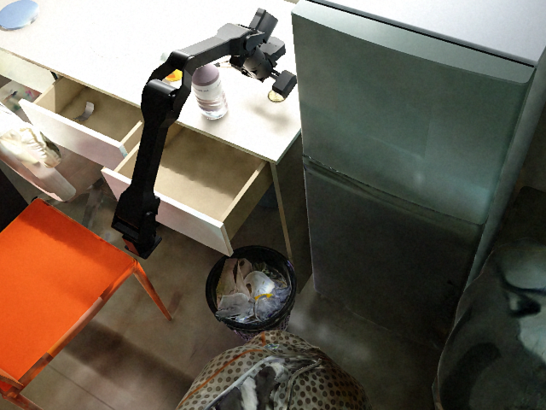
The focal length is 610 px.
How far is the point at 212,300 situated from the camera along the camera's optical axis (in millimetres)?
1865

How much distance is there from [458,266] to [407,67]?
613 millimetres

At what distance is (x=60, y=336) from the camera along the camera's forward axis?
1661 millimetres

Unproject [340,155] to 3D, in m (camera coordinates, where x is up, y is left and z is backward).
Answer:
(0.116, -0.157, -1.420)

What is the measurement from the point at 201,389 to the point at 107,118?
852 millimetres

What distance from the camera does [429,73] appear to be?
1089mm

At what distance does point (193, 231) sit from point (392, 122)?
0.601m

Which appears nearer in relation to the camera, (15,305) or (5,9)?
(15,305)

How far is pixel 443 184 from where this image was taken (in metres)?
1.299

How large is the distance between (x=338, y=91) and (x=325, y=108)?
7.2cm

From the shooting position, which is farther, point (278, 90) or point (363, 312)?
point (363, 312)

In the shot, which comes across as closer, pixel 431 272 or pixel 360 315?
pixel 431 272

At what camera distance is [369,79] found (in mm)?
1181

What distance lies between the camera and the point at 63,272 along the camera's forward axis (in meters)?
1.775

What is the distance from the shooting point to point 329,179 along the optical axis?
152.6 centimetres

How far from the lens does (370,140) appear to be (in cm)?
131.7

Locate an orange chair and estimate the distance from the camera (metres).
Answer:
(69, 261), 1.792 metres

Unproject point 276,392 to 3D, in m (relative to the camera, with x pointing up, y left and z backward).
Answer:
(-0.450, -0.009, -1.477)
